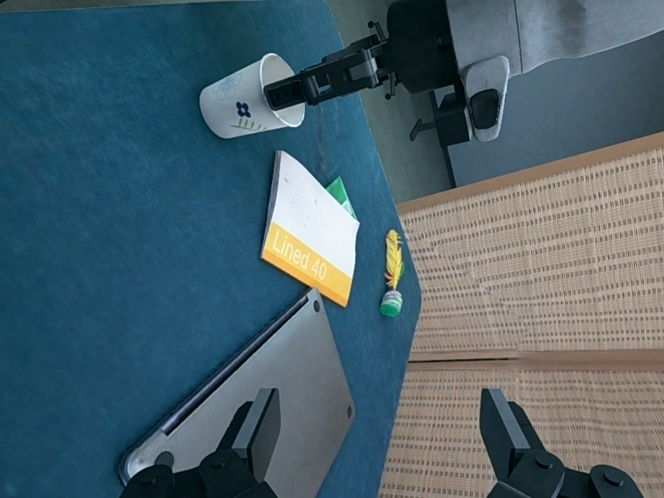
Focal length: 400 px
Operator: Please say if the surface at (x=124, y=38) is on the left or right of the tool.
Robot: Left.
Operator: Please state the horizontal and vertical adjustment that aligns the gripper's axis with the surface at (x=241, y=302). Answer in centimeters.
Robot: Go 14.2 cm left and 4.9 cm down.
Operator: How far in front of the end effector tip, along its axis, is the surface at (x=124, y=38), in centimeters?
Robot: Looks like 21.1 cm.
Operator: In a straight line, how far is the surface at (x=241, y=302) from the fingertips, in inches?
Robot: It measures 11.0 in.
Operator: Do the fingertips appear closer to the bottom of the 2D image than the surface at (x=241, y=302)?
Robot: Yes.
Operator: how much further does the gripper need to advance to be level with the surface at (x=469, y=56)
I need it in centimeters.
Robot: Estimated 17.8 cm.
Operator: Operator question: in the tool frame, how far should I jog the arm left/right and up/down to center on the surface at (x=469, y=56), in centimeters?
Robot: Go 6.8 cm right and 17.2 cm up.
